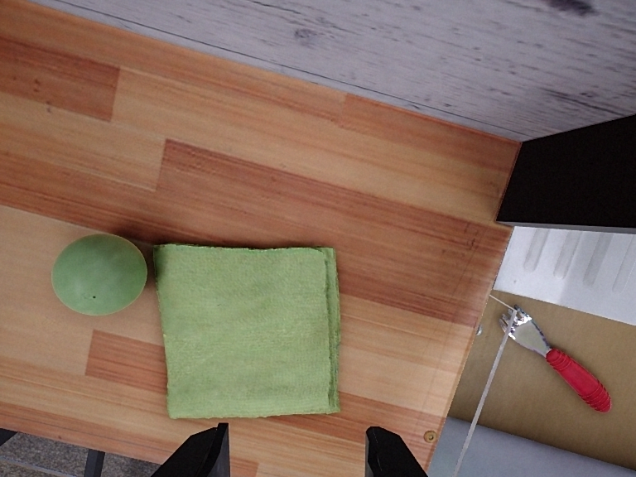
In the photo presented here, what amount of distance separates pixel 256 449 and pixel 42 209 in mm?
189

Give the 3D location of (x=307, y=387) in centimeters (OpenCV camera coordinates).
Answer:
(-0.6, 8.7, 19.4)

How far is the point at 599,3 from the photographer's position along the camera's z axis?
0.237 feet

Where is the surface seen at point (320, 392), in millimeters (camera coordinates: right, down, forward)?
(2, 90, 194)

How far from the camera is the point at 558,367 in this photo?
0.298 m

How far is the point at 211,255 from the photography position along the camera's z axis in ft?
0.599

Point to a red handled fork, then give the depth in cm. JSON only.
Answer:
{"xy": [599, 394], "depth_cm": 29.8}

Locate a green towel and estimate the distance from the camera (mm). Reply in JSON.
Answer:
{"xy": [234, 355], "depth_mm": 191}

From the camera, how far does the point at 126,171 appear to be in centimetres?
18.4

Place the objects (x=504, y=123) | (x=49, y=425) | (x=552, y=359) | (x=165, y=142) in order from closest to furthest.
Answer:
1. (x=504, y=123)
2. (x=165, y=142)
3. (x=49, y=425)
4. (x=552, y=359)

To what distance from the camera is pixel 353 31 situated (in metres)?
0.112

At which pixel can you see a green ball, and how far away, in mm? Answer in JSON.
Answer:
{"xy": [114, 285], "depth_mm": 157}

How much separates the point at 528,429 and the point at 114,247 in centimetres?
38.3

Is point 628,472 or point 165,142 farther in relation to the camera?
point 628,472

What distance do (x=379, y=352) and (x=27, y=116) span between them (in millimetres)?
237

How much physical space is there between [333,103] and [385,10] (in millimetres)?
84

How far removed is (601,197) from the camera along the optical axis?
122 millimetres

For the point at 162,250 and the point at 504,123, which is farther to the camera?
the point at 162,250

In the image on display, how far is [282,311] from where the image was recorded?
0.187 m

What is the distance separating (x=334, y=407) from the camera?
0.654 ft
